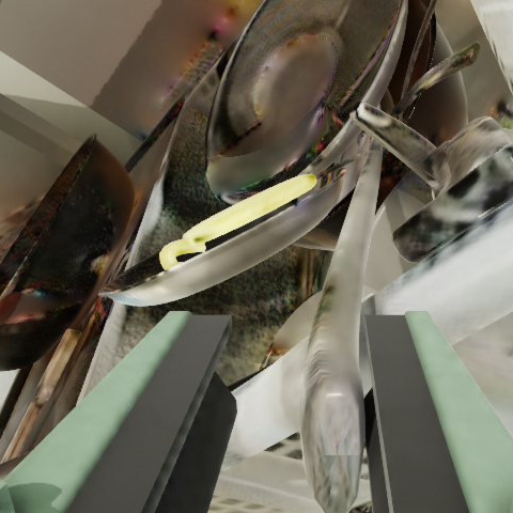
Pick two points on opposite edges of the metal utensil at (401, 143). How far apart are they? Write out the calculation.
Real size ≈ 1.7 cm
Endpoints: (393, 153), (414, 131)
Size in the image = sqrt((414 - 393)^2 + (153 - 131)^2) = 30 px
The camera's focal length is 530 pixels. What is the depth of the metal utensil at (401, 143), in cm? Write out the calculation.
Distance from the camera = focal length * real size / size in the image = 530 * 1.7 / 30 = 30.0 cm
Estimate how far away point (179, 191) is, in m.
0.495
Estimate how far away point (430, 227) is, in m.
0.142
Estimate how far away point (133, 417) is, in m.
0.068
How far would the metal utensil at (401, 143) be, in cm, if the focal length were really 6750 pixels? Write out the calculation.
Distance from the camera = focal length * real size / size in the image = 6750 * 1.7 / 30 = 382.5 cm
